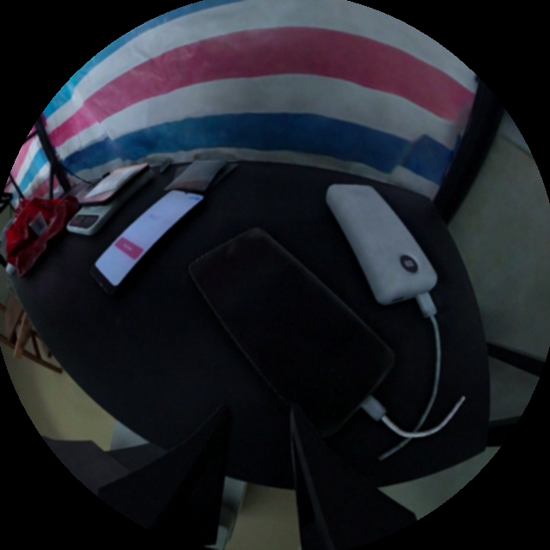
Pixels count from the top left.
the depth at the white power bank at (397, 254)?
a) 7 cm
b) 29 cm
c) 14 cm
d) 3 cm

c) 14 cm

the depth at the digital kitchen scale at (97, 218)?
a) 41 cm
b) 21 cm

b) 21 cm

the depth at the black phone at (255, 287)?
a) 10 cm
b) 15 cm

b) 15 cm

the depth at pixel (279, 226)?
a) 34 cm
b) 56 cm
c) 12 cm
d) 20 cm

d) 20 cm

